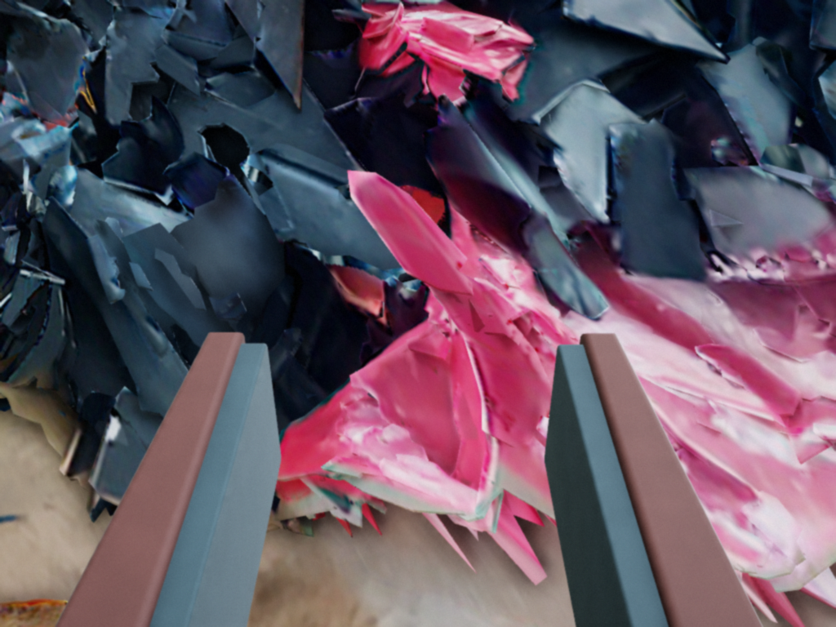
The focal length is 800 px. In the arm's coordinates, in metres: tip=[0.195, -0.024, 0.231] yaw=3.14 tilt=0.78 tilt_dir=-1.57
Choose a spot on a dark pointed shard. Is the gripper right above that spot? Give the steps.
Dark pointed shard: pixel (288, 49)
Going straight down, the gripper lands at: (420, 456)
Error right in the image: about -0.056 m
Error up in the image: about 0.171 m
Image right, in the arm's axes = (cos(yaw), sin(yaw)) = (cos(3.14), sin(3.14)) = (-1.000, 0.002)
Image up, in the arm's axes = (-sin(yaw), cos(yaw)) = (-0.002, -1.000)
Move = error right * image right + error up * image up = -0.056 * (-1.000, 0.002) + 0.171 * (-0.002, -1.000) = (0.056, -0.171) m
New position = tip + move = (0.195, -0.024) + (0.056, -0.171) = (0.251, -0.195) m
Distance to move = sqrt(0.056^2 + (-0.171)^2) = 0.180 m
Lined up (within 0.02 m)? 0.180 >= 0.02, so no
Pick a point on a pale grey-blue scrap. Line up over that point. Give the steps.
Pale grey-blue scrap: pixel (749, 102)
Going straight down, the gripper lands at: (420, 456)
Error right in the image: about 0.124 m
Error up in the image: about 0.129 m
Image right, in the arm's axes = (cos(yaw), sin(yaw)) = (cos(3.14), sin(3.14)) = (-1.000, 0.002)
Image up, in the arm's axes = (-sin(yaw), cos(yaw)) = (-0.002, -1.000)
Move = error right * image right + error up * image up = 0.124 * (-1.000, 0.002) + 0.129 * (-0.002, -1.000) = (-0.124, -0.129) m
New position = tip + move = (0.195, -0.024) + (-0.124, -0.129) = (0.071, -0.153) m
Distance to move = sqrt((-0.124)^2 + (-0.129)^2) = 0.179 m
Already lined up (within 0.02 m)? 0.179 >= 0.02, so no
